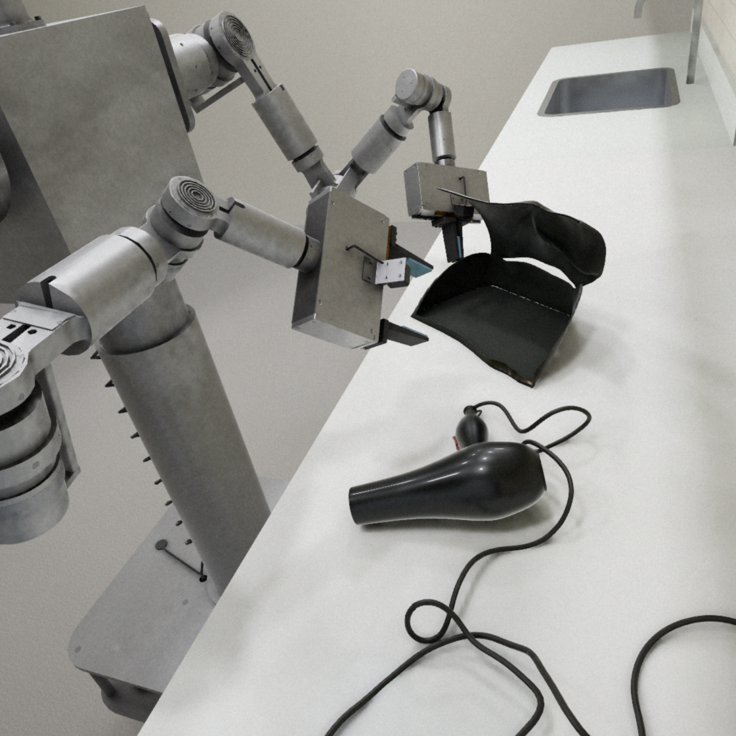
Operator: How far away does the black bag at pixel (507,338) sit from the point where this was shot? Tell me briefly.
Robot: It's roughly 986 millimeters from the lens.
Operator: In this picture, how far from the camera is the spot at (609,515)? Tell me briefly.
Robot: I'd estimate 666 millimeters.
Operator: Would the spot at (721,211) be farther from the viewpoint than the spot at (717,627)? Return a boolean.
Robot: true
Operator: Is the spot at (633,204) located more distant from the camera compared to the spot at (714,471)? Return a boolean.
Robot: true
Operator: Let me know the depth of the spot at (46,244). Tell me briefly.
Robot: That's 734 millimeters.
